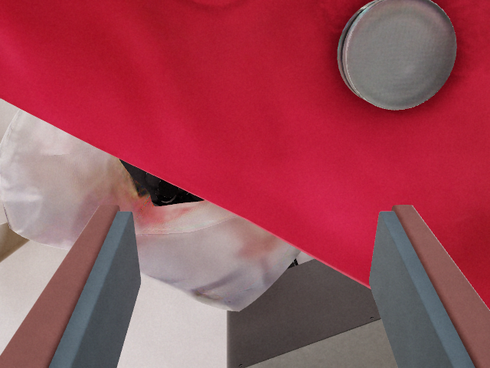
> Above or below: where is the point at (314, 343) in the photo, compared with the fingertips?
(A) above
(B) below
(B)
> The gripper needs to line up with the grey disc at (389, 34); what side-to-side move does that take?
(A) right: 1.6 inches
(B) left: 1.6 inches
(A)
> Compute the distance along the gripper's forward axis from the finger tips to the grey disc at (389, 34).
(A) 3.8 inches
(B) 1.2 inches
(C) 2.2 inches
(C)
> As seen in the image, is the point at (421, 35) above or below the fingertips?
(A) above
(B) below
(A)
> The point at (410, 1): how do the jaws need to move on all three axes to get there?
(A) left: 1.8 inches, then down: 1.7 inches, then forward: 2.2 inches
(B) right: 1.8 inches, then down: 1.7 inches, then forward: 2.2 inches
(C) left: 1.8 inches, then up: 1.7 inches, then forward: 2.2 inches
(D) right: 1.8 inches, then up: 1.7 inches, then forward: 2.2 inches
(D)
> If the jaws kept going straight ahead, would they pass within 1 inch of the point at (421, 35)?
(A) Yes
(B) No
(B)
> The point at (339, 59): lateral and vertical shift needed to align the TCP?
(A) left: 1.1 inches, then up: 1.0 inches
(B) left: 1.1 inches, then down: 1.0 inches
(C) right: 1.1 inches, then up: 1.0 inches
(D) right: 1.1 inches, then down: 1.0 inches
(C)
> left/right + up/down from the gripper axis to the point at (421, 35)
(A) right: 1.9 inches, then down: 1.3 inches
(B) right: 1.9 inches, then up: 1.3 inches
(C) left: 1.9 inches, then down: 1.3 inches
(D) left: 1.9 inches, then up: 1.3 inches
(B)
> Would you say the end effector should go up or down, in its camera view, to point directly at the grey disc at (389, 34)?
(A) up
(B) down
(A)
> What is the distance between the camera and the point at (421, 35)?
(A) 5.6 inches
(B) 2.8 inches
(A)
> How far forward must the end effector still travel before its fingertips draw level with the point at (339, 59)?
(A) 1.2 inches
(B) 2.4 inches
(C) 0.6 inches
(B)
